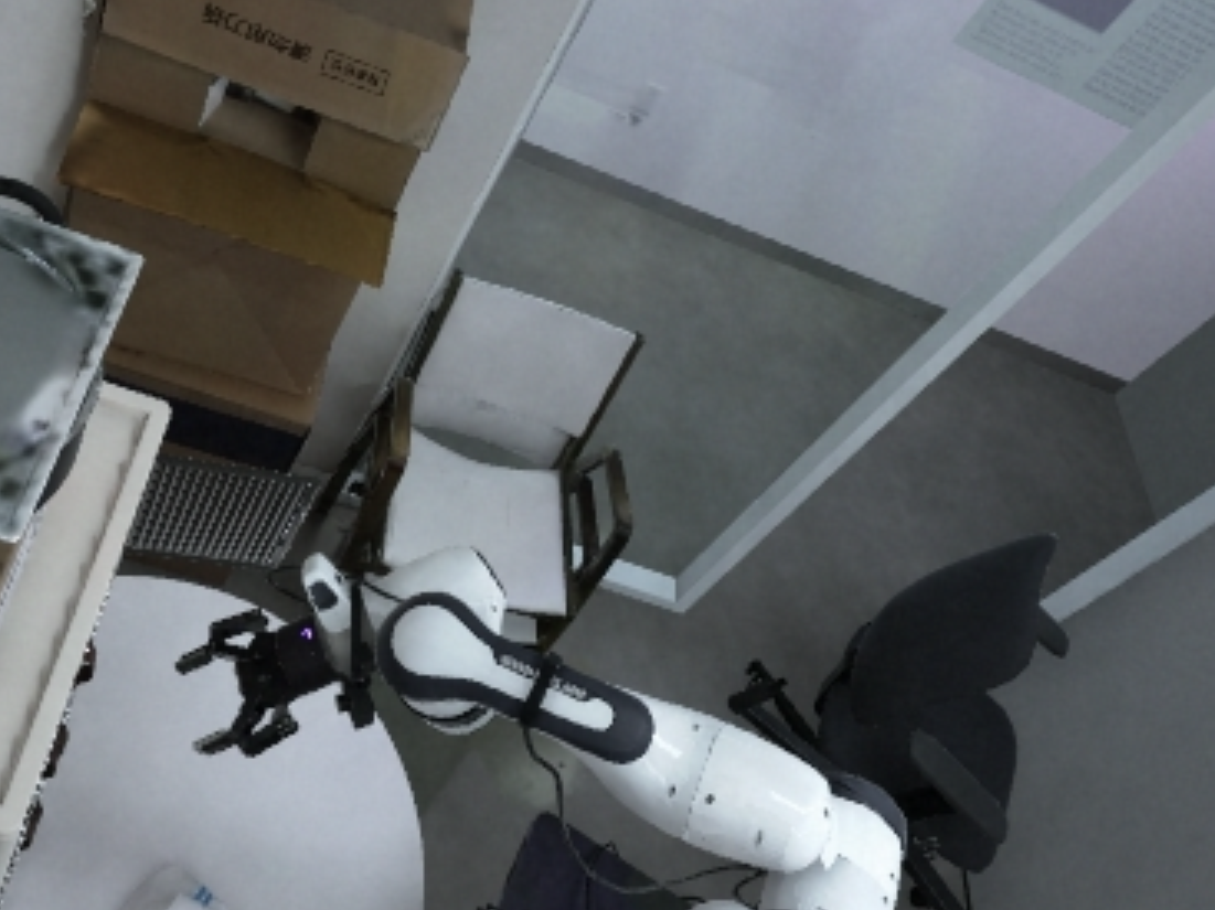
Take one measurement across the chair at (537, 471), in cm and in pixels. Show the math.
Actual size ≈ 62.6 cm
Edges: (376, 403), (632, 511)
Size in the image = √((632 − 376)² + (511 − 403)²) = 278 px
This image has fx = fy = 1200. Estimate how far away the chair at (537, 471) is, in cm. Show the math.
Distance from the camera = focal length × actual size ÷ size in the image = 1200 × 62.6 ÷ 278 = 270.2 cm
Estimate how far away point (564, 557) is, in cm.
260.3
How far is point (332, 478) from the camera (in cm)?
301.1
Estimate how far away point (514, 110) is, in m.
2.234
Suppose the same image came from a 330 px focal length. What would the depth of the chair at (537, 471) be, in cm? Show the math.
Distance from the camera = focal length × actual size ÷ size in the image = 330 × 62.6 ÷ 278 = 74.3 cm
